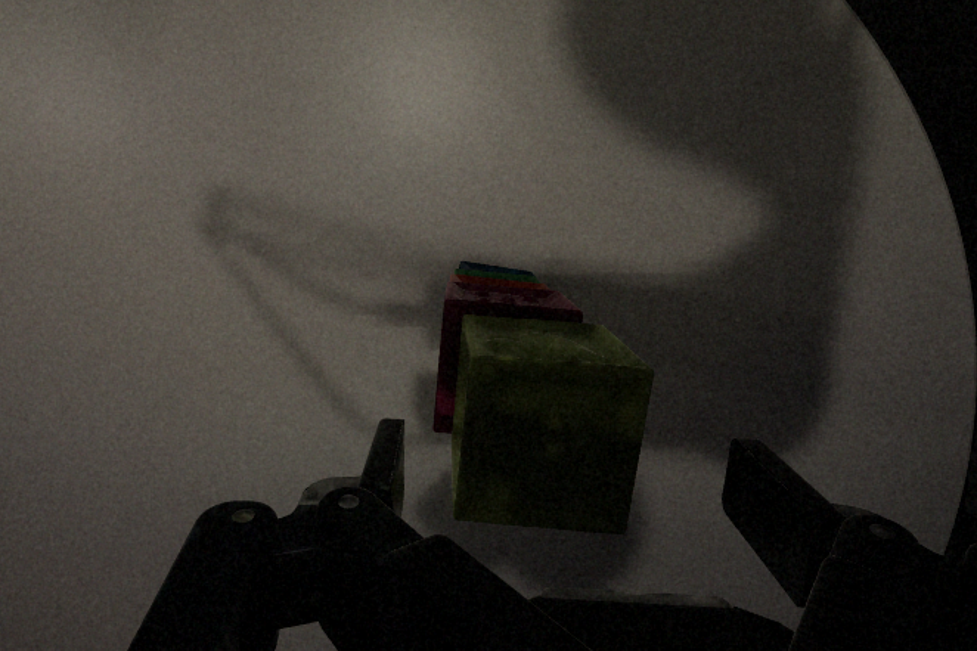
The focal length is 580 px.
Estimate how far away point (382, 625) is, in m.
0.09
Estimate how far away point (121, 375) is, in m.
0.46
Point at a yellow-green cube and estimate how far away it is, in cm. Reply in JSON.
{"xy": [576, 391], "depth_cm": 17.1}
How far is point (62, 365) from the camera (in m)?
0.46
